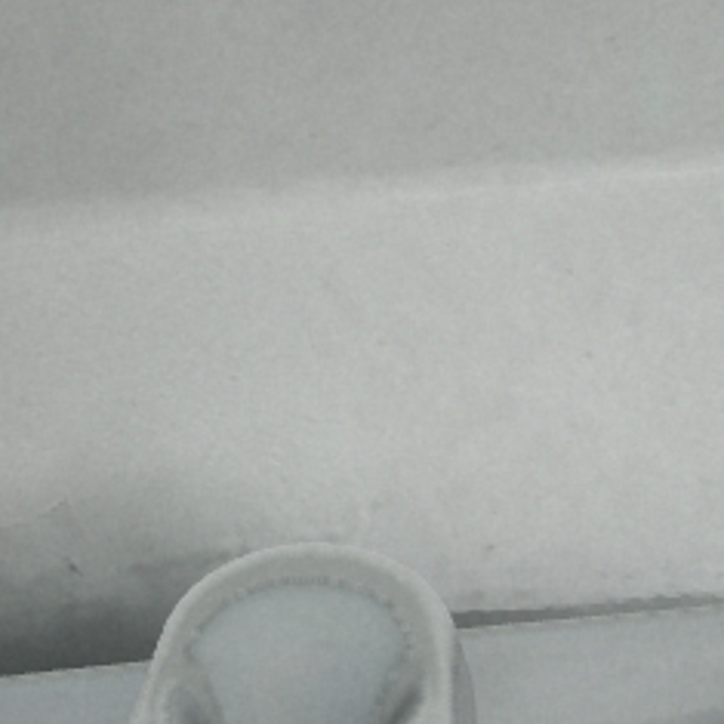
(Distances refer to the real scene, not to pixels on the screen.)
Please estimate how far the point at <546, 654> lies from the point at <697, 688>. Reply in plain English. In the real scene, the point at <546, 654> and the point at <697, 688> are separated by 0.030 m, point to point.
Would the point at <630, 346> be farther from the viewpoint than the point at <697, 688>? yes
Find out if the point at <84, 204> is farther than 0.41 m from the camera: no
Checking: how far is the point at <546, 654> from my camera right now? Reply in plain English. The camera sees the point at <546, 654> at a depth of 0.265 m.
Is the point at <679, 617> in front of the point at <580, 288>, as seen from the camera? yes
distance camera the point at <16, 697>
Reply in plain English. The distance from the camera to the point at <16, 697> comes out to 0.266 m.
